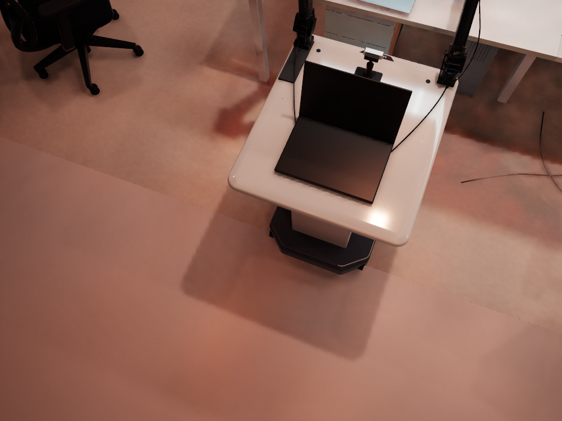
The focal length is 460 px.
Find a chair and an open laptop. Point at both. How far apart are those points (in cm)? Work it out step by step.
Chair: pixel (69, 21), depth ≈ 238.5 cm
Open laptop: pixel (333, 152), depth ≈ 170.6 cm
Difference across the image ≈ 151.1 cm
Depth difference = 238.5 - 170.6 = 67.9 cm
Straight-line distance = √(difference across the image² + depth difference²) = √(151.1² + 67.9²) = 165.7 cm
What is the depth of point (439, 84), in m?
1.83
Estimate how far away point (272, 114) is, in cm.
180.7
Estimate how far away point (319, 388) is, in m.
2.10
